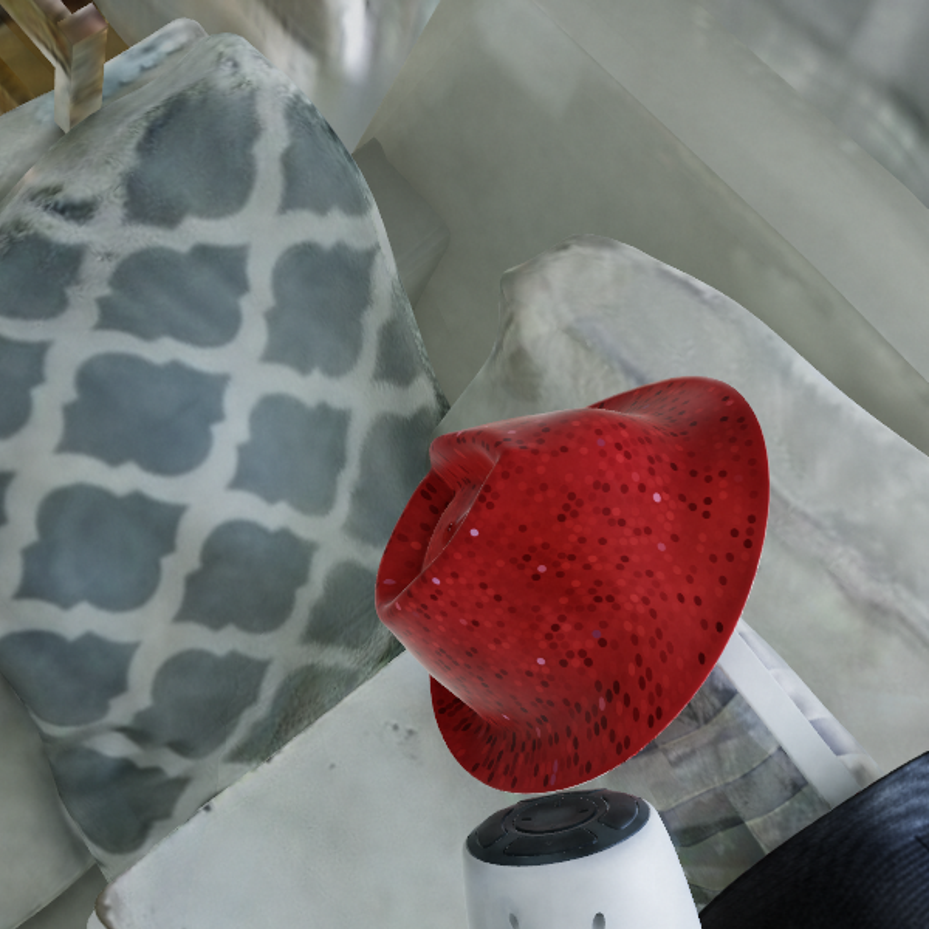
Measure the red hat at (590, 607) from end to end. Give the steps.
True span ~ 15.8 cm
Endpoints: (542, 413), (628, 758)
Apparent span = sqrt((628 - 542)**2 + (758 - 413)**2) = 356 px
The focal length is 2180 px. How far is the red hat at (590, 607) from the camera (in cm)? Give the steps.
Depth = focal length * true span / apparent span = 2180 * 15.8 / 356 = 96.8 cm
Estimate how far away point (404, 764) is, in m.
1.189
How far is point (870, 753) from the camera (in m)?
1.224
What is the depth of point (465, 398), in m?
1.349
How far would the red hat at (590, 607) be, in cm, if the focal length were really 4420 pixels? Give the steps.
Depth = focal length * true span / apparent span = 4420 * 15.8 / 356 = 196.2 cm
